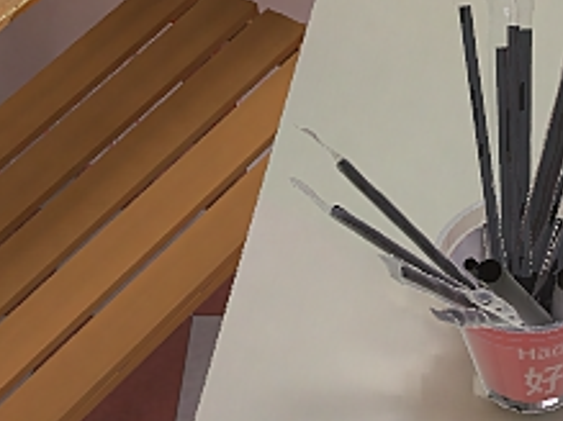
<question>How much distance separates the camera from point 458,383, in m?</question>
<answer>1.29</answer>
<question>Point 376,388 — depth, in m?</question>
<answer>1.29</answer>
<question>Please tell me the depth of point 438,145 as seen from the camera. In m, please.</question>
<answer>1.41</answer>
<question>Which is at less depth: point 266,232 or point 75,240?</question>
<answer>point 266,232</answer>
